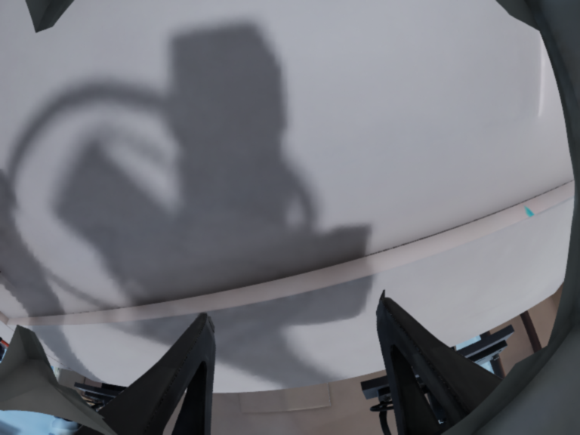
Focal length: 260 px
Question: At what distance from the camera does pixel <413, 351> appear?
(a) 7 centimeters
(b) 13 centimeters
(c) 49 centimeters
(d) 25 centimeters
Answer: (a) 7 centimeters

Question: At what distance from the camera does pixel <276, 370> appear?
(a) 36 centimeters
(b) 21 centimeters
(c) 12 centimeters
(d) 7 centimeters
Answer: (b) 21 centimeters

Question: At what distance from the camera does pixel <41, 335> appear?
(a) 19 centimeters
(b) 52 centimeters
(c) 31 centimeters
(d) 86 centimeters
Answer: (a) 19 centimeters

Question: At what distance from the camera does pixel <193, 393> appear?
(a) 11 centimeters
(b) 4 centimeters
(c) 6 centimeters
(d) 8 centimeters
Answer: (d) 8 centimeters

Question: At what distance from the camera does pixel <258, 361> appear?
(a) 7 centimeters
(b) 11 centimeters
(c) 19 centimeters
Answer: (c) 19 centimeters

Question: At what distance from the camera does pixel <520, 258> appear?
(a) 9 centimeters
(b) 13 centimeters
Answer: (b) 13 centimeters

